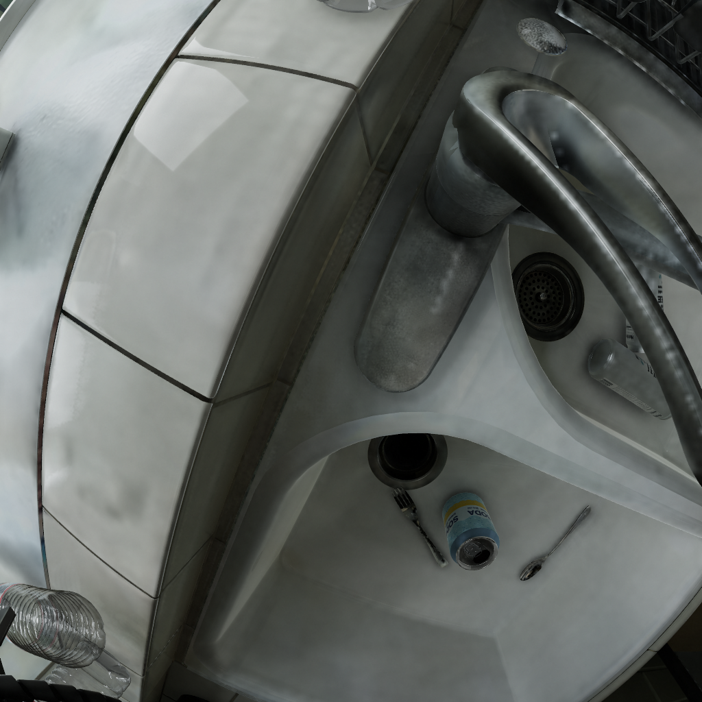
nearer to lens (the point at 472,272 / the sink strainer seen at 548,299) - The point at 472,272
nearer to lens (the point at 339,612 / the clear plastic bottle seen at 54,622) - The clear plastic bottle seen at 54,622
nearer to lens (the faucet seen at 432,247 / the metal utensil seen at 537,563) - The faucet
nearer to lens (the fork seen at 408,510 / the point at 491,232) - The point at 491,232
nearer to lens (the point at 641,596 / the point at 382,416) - The point at 382,416
